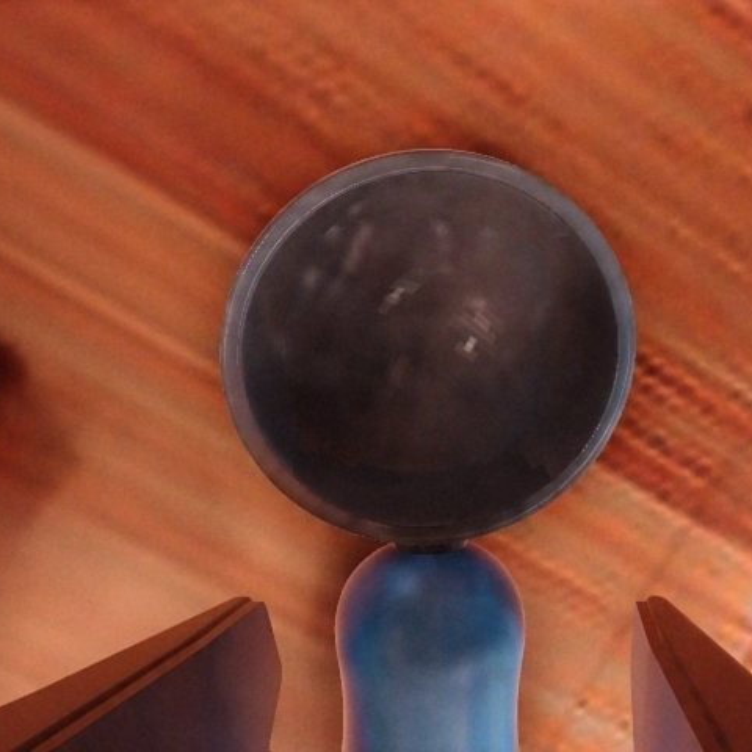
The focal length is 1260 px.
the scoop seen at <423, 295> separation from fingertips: 3.4 cm
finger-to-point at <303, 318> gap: 3.3 cm
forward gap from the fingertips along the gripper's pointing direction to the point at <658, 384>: 2.9 cm
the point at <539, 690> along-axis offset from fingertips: 0.8 cm
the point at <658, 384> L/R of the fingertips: Right
